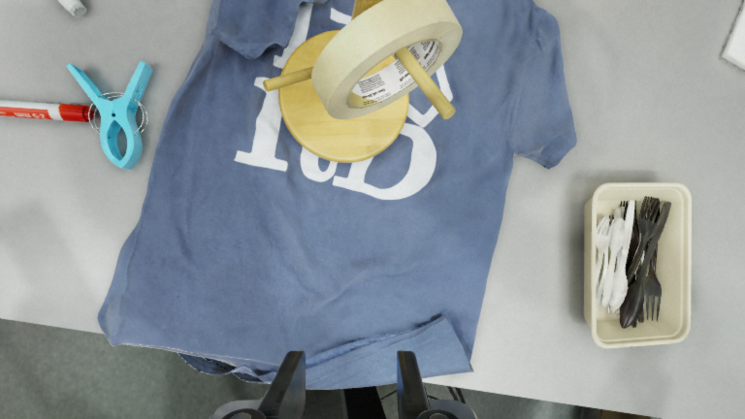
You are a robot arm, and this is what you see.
- Tell me whether the jaws would still fall short of the blue clip at [128, 102] once pushed 36cm along their axis.
- nope
- State the lateral offset of pixel [272, 69] with respect to the gripper tips. [centimetres]
- left: 11.6cm
- For alignment with the beige tape roll at [411, 18], how should the TCP move across and up or down in its own frame? [centimetres]
- right: 3.1cm, then up: 17.2cm
- Give the straight-line distance between pixel [453, 148] and the tool tip. [centimetres]
- 39.8cm
- In the left-right direction, how far is the blue clip at [128, 102] from the fingers? [centimetres]
- left: 26.6cm
- distance left right from fingers to pixel [498, 186]? [centimetres]
- right: 18.0cm
